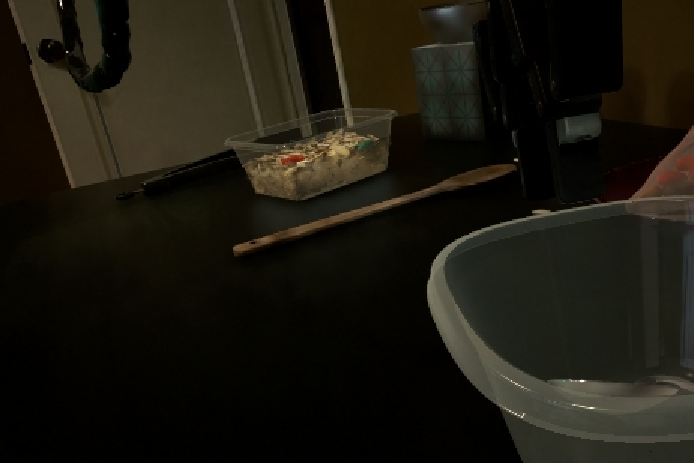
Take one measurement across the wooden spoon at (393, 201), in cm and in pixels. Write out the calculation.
Physical span ≈ 30.5 cm
Edges: (233, 249), (515, 166)
Apparent span = √((515 − 233)² + (249 − 166)²) = 294 px
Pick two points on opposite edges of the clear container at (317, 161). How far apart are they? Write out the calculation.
Physical span ≈ 17.4 cm
Edges: (246, 174), (390, 134)
Apparent span = √((390 − 246)² + (174 − 134)²) = 149 px
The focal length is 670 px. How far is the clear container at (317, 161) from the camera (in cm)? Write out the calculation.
Distance = focal length × physical span ÷ apparent span = 670 × 17.4 ÷ 149 = 78.2 cm
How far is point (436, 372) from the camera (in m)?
0.370
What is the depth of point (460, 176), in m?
0.716
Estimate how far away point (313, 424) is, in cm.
33.8
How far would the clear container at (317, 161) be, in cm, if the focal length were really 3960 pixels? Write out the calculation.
Distance = focal length × physical span ÷ apparent span = 3960 × 17.4 ÷ 149 = 462.4 cm
